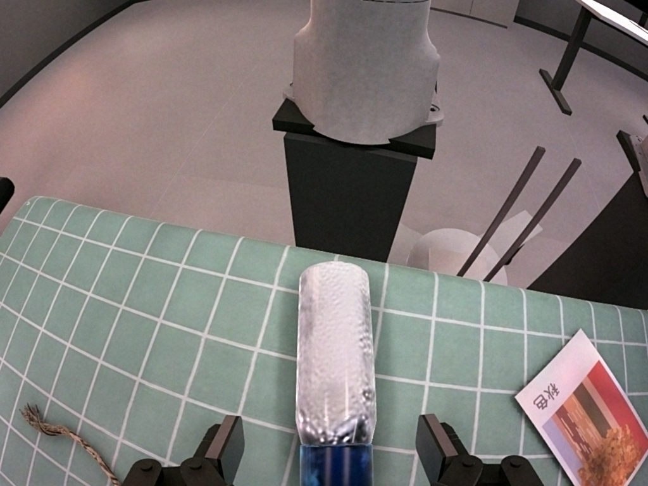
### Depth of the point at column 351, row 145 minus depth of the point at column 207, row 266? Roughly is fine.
3 inches

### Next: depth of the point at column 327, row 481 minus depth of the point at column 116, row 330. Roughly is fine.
-3 inches

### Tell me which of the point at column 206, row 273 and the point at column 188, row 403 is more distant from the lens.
The point at column 206, row 273

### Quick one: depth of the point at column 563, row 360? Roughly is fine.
8 inches

